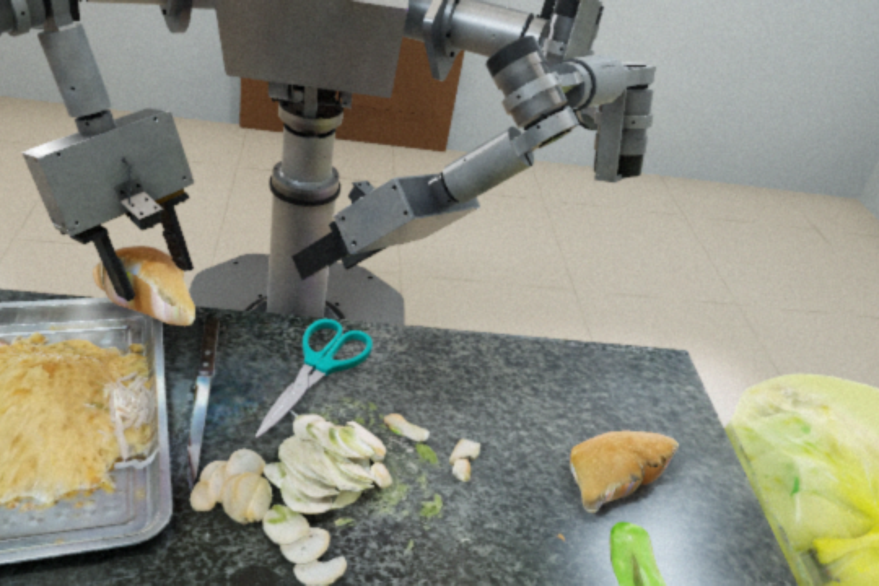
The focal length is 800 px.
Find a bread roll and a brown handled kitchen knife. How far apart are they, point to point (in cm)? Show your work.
Bread roll: at (635, 463), depth ≈ 92.2 cm
Brown handled kitchen knife: at (205, 371), depth ≈ 98.7 cm
Difference in the image plane ≈ 52.1 cm
Depth difference = 98.7 − 92.2 = 6.5 cm
Straight-line distance = √(difference in the image plane² + depth difference²) = √(52.1² + 6.5²) = 52.5 cm
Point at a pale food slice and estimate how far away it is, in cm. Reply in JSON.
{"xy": [319, 489], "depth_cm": 86.1}
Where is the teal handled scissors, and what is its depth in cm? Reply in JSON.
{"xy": [292, 393], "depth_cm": 98.9}
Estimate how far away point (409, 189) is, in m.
0.77
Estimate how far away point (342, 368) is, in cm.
103.8
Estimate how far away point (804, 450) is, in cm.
107.5
